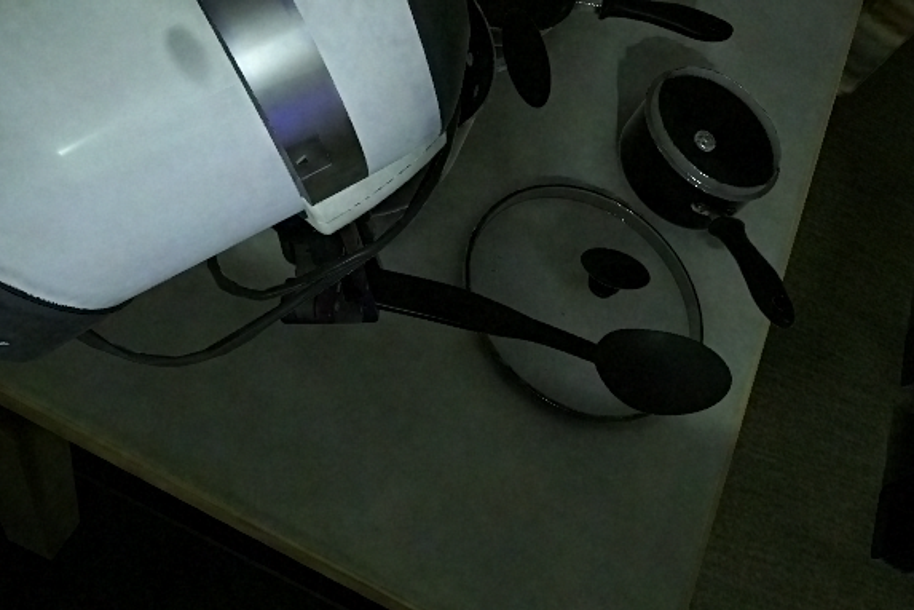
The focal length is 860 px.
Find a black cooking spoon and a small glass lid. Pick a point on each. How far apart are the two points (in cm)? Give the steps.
Black cooking spoon: at (645, 380), depth: about 60.0 cm
Small glass lid: at (699, 120), depth: about 84.0 cm
Difference in the image plane: about 26.8 cm
Depth difference = 84.0 - 60.0 = 24.0 cm
Straight-line distance = sqrt(difference in the image plane^2 + depth difference^2) = sqrt(26.8^2 + 24.0^2) = 36.0 cm
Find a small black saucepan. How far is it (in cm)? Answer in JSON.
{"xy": [662, 197], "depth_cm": 81.2}
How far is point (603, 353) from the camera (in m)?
0.582
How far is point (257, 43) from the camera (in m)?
0.202
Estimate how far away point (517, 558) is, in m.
0.642
